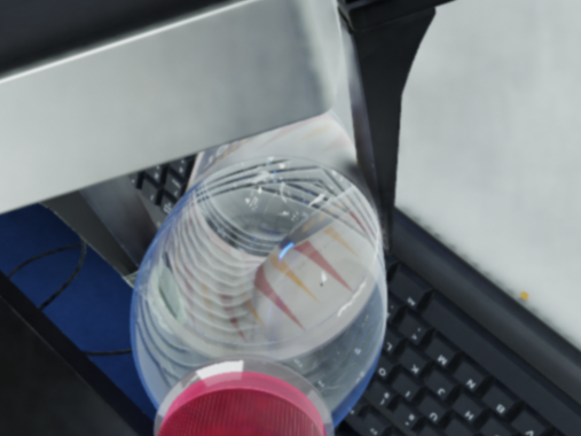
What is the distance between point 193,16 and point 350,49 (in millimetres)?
96

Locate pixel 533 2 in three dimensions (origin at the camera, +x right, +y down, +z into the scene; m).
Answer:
(0.092, -0.081, 0.273)

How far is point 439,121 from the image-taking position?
1.084 ft

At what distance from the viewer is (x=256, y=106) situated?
11.3 centimetres

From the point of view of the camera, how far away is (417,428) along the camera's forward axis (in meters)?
0.404

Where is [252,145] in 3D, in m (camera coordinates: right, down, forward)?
(-0.011, -0.021, 0.217)

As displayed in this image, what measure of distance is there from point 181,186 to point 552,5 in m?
0.259

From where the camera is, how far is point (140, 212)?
0.224m

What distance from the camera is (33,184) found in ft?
0.386

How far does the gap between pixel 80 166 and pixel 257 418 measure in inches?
1.92

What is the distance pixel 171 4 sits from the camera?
10.4 centimetres

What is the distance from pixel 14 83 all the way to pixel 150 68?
19 millimetres

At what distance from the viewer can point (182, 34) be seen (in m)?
0.103

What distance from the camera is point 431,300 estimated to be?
358 mm

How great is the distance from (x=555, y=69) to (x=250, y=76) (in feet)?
0.673

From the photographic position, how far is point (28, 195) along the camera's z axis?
119 millimetres

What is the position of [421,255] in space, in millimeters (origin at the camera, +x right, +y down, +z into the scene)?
(66, 19, 358)

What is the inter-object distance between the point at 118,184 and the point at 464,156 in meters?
0.173
